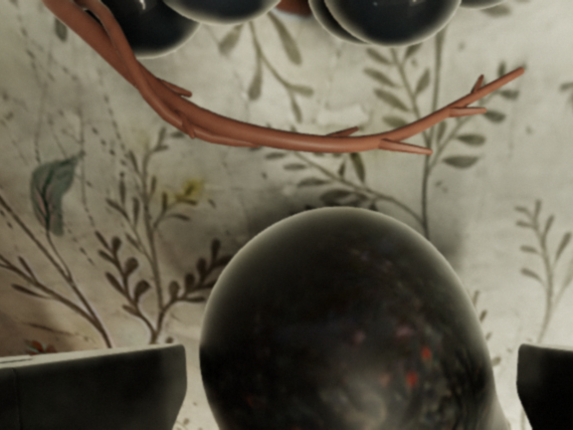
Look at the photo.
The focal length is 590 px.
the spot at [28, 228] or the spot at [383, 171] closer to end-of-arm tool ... the spot at [383, 171]
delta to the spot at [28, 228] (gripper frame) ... left 83 mm, up 20 mm and forward 36 mm
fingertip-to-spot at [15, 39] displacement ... left 70 mm, up 65 mm and forward 15 mm
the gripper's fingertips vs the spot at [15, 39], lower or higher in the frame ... lower
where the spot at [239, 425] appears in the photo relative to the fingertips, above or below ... below
